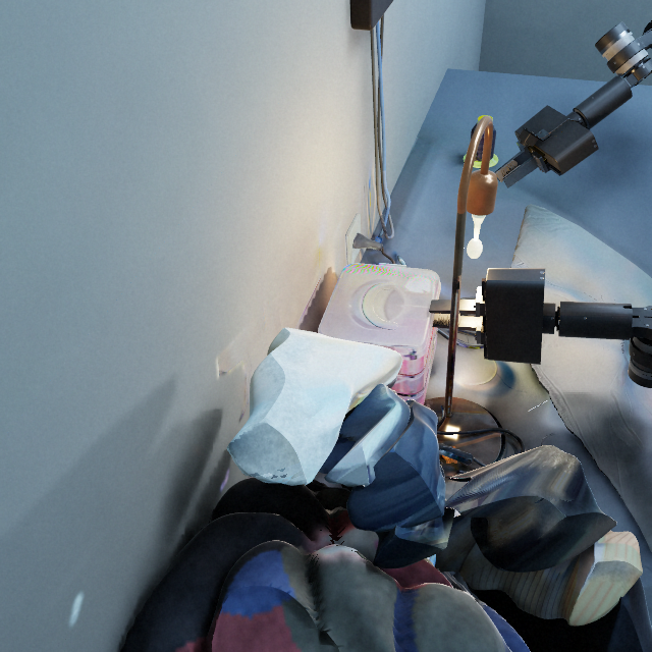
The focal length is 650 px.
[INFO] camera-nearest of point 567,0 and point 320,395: point 320,395
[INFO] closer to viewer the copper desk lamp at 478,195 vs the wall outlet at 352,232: the copper desk lamp
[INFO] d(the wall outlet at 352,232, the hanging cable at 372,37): 309 millimeters
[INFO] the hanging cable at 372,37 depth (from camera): 977 millimeters
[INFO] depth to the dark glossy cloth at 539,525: 611 millimeters
